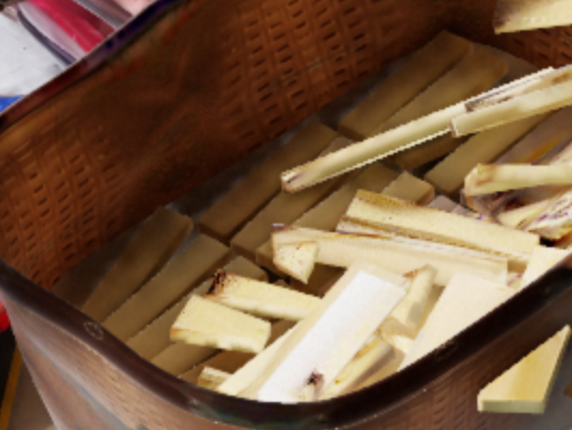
Looking at this photo, what's the depth of the surface at 426,366 (metres)? -> 2.61 meters.
Looking at this photo, what's the depth of the surface at 325,405 (metres)? -> 2.59 meters.
Looking at this photo, what's the depth of the surface at 284,381 (metres)? -> 2.70 meters.
Looking at this photo, what's the depth of the surface at 3,388 (metres)? -> 2.91 meters.
Looking at this photo, what's the depth of the surface at 46,306 (metres)? -> 2.68 meters.
